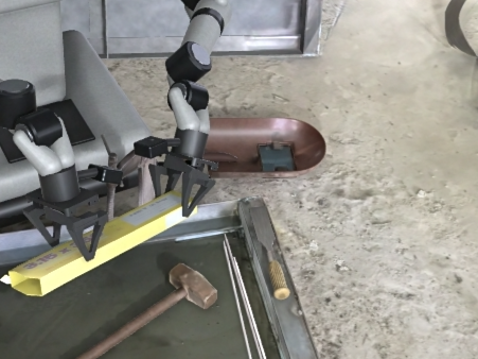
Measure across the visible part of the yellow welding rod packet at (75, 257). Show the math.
Actual size ≈ 31.5 cm
Opposite edges: (14, 288), (181, 205)
Size in pixels = √((181 − 14)² + (288 − 205)²) = 186 px
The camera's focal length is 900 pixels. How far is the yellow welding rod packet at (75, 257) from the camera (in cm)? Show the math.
Depth = focal length × actual size / size in pixels = 900 × 31.5 / 186 = 152.4 cm
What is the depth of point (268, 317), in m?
1.791
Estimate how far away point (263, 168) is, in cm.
226.7
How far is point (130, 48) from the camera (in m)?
2.577
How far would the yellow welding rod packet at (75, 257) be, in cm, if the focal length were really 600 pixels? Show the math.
Depth = focal length × actual size / size in pixels = 600 × 31.5 / 186 = 101.6 cm
